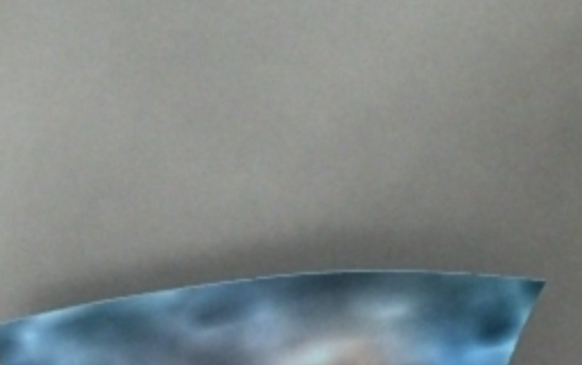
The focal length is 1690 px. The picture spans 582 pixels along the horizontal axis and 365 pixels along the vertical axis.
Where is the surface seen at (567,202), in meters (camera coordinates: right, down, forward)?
(0.024, 0.002, 0.150)

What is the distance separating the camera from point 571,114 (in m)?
0.147

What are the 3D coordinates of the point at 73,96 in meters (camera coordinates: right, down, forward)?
(-0.019, -0.007, 0.145)

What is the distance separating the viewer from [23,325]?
141 mm

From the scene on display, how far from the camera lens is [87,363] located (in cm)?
14.3

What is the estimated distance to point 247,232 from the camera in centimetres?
15.0

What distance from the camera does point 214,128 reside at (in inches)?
5.76

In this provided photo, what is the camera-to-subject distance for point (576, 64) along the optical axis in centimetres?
14.6

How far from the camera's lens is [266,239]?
0.150 meters

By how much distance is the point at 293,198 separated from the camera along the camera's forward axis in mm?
149

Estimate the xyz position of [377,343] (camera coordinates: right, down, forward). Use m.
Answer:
(0.007, 0.014, 0.143)

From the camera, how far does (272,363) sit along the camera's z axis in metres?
0.143
